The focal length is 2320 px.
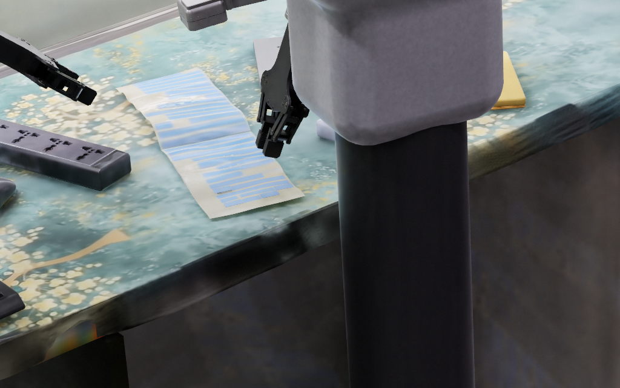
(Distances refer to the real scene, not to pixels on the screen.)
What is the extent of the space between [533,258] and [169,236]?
2.253 ft

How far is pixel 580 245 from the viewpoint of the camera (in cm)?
283.4

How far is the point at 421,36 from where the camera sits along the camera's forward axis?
214.3 cm

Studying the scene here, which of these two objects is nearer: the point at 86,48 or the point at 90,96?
the point at 90,96

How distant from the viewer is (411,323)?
7.518 ft

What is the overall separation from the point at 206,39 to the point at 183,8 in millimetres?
484

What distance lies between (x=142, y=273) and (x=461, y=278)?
12.50 inches

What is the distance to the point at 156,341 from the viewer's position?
10.332 feet

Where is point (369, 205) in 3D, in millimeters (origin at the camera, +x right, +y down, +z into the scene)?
(57, 11, 2243)

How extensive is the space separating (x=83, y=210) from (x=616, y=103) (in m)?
0.634

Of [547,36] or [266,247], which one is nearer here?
[266,247]

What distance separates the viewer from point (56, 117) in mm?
2655

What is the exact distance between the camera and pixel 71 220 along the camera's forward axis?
2428 millimetres

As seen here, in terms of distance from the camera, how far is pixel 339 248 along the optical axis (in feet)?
10.847

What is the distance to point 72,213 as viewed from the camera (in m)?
2.441

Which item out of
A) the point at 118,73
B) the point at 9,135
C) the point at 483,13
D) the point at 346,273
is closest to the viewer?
the point at 483,13

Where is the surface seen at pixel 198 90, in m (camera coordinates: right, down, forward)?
(-0.128, -0.119, 2.674)
